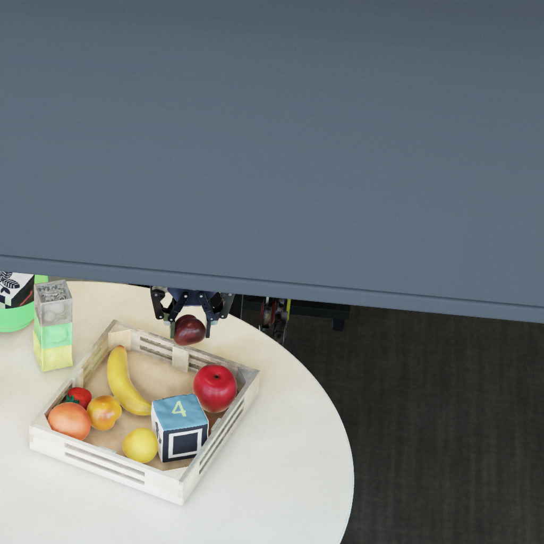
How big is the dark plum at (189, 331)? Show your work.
True size ≈ 5.2 cm
Endpoints: (189, 314), (189, 345)
Size in the image = 345 - 314 = 31 px
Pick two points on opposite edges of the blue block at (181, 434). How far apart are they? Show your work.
True size ≈ 10.5 cm
Endpoints: (175, 395), (185, 458)
Size in the image = sqrt((185 - 175)^2 + (458 - 395)^2) = 64 px
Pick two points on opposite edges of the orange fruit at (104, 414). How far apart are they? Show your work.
True size ≈ 5.6 cm
Endpoints: (99, 396), (109, 428)
Size in the image = sqrt((109 - 99)^2 + (428 - 396)^2) = 34 px
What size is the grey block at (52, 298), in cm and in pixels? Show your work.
True size ≈ 7.4 cm
Endpoints: (50, 281), (56, 324)
Size in the image = sqrt((56 - 50)^2 + (324 - 281)^2) = 43 px
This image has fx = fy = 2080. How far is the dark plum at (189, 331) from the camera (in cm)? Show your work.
Distance = focal length * true size / size in the image = 2080 * 5.2 / 31 = 348.9 cm
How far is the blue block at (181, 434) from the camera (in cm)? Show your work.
Distance = focal length * true size / size in the image = 2080 * 10.5 / 64 = 341.2 cm
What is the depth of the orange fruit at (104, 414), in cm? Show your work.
Distance = focal length * true size / size in the image = 2080 * 5.6 / 34 = 342.6 cm
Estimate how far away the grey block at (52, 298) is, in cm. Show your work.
Distance = focal length * true size / size in the image = 2080 * 7.4 / 43 = 358.0 cm
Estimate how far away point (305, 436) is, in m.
3.502
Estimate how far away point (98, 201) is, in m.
2.081
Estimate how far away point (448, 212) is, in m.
2.057
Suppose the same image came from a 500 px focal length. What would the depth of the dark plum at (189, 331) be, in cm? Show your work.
Distance = focal length * true size / size in the image = 500 * 5.2 / 31 = 83.9 cm
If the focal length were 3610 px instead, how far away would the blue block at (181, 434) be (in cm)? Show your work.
Distance = focal length * true size / size in the image = 3610 * 10.5 / 64 = 592.3 cm
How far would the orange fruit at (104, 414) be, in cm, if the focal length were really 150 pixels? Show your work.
Distance = focal length * true size / size in the image = 150 * 5.6 / 34 = 24.7 cm
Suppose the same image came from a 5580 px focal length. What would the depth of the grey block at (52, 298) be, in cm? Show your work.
Distance = focal length * true size / size in the image = 5580 * 7.4 / 43 = 960.3 cm
